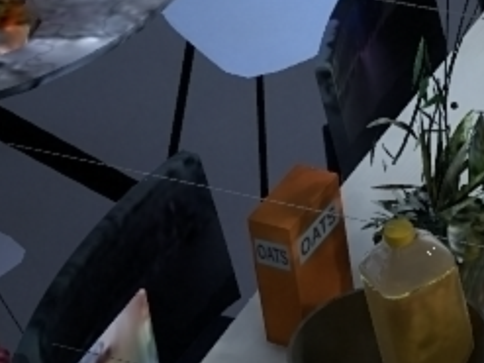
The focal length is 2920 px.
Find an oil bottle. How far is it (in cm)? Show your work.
Position in the image: (404, 275)
Endpoints: (372, 320), (464, 297)
Apparent size = √((464 - 372)² + (320 - 297)²) = 95 px
True size ≈ 12.5 cm
Depth = focal length × true size / apparent size = 2920 × 12.5 / 95 = 384.2 cm
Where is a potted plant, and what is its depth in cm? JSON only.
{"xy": [441, 197], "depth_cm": 389.2}
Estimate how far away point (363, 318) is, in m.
3.950
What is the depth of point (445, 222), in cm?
393.4
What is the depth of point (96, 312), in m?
4.169
